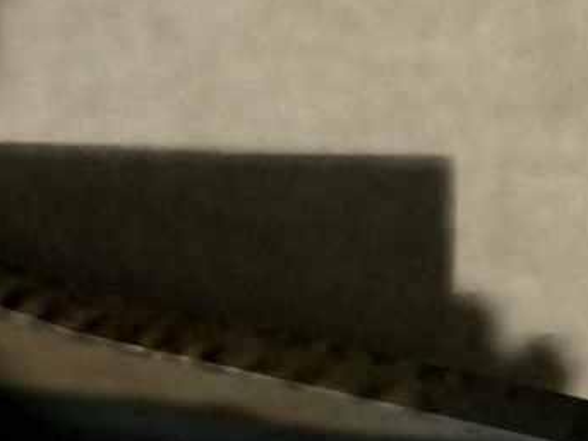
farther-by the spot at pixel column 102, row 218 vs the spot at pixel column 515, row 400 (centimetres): 3.4
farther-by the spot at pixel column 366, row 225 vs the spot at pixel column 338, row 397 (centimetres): 3.7
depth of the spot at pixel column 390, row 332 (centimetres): 16.1
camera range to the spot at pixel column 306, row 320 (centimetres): 15.9
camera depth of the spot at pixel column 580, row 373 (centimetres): 16.6
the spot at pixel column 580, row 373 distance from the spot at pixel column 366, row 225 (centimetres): 3.4
